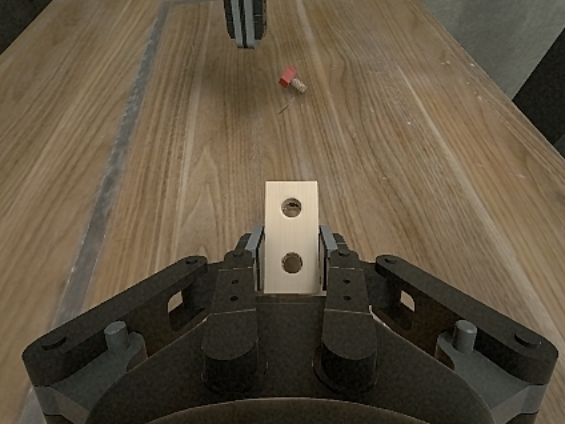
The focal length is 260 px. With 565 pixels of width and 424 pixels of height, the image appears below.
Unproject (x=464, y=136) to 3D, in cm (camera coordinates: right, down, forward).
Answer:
(20.4, -8.4, 28.3)

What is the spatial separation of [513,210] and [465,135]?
0.100 m

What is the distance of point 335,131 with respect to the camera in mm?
304

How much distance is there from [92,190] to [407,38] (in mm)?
484

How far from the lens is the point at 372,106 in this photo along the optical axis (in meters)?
0.324

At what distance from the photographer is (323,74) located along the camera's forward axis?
36.9 cm

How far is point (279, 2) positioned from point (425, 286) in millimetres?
610

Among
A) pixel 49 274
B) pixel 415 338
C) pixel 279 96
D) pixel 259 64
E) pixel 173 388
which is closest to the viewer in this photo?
pixel 173 388

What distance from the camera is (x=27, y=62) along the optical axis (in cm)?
44.9

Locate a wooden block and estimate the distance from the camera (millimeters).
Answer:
(285,243), 142 millimeters

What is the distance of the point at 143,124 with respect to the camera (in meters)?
0.338

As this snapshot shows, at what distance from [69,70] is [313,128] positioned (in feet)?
1.321

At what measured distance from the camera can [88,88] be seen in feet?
1.286

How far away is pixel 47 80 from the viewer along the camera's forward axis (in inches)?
16.23

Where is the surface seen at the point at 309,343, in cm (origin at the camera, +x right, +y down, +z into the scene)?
(0.8, 3.4, 6.8)

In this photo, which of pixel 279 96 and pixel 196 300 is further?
pixel 279 96

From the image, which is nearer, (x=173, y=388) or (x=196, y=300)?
(x=173, y=388)

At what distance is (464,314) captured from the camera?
75 mm
